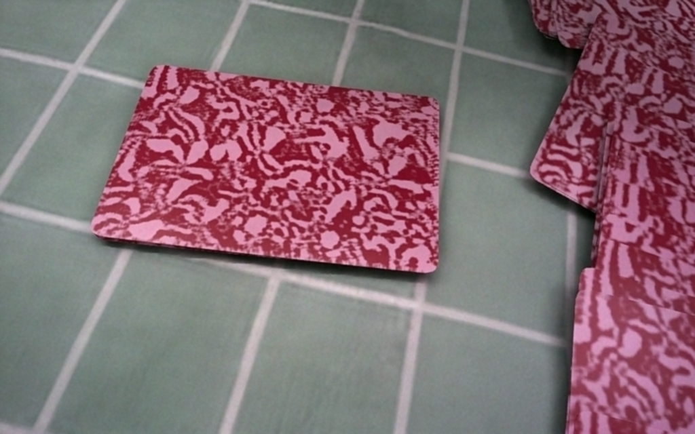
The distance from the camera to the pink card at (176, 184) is 121 mm.
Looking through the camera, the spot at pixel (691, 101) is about 143 mm away.
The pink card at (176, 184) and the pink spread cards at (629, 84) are 139 mm apart.
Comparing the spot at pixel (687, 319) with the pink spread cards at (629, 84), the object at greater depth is the pink spread cards at (629, 84).
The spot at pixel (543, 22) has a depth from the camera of 157 mm.
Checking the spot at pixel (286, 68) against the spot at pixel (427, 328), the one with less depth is the spot at pixel (427, 328).
